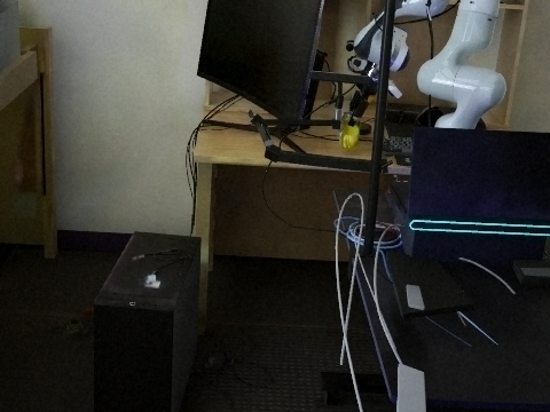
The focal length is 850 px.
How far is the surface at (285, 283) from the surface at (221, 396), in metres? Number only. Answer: 0.91
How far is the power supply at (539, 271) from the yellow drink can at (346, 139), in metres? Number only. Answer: 0.96
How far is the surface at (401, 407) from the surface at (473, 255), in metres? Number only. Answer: 0.73
